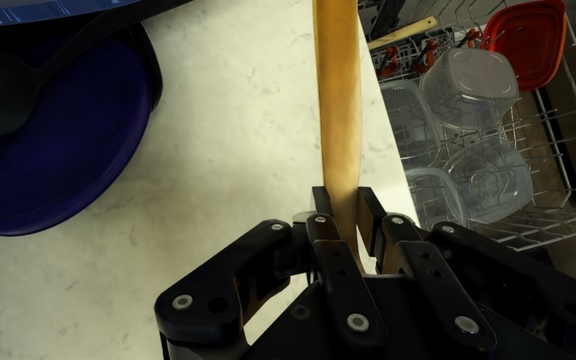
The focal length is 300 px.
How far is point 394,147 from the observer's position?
28.8 cm

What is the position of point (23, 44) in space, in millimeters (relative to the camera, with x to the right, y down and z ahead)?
(-247, -126, 280)

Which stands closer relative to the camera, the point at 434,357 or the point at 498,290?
the point at 434,357

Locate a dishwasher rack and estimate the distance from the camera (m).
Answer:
(417,67), 0.662 m

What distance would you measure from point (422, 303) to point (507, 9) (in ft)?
2.536

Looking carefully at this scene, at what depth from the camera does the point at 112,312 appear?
0.920ft

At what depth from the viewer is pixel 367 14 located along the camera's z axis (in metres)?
0.863

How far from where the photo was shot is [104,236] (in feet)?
0.936

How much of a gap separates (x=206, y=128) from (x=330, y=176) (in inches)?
6.60

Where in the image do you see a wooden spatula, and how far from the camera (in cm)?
(398, 33), 68.6 cm

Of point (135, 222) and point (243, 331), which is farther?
point (135, 222)

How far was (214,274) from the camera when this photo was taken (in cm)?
9.2

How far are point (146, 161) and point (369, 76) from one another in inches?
9.09

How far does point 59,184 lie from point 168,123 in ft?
0.346

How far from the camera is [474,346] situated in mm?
65

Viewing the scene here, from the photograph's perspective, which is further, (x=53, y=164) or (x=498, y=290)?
(x=53, y=164)

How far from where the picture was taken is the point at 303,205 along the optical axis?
28.5cm

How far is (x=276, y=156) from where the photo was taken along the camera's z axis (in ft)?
0.946

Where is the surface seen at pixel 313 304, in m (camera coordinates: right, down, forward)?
(0.007, 0.035, 0.086)
